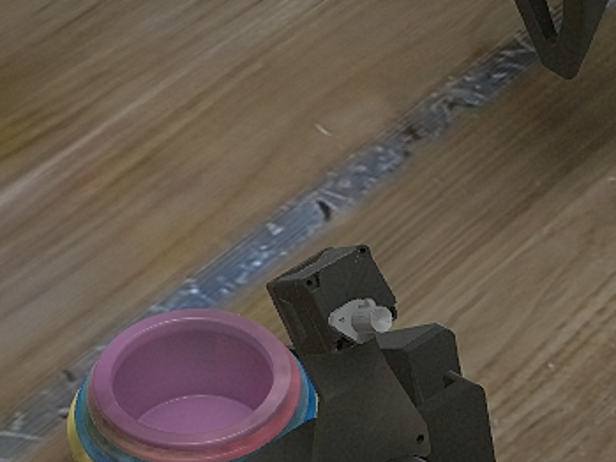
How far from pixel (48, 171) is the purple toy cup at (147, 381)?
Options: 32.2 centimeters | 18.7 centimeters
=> 18.7 centimeters
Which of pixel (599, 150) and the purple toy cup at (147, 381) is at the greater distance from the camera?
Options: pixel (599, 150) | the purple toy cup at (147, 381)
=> pixel (599, 150)
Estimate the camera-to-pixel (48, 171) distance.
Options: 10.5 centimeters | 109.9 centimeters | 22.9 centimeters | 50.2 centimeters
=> 109.9 centimeters
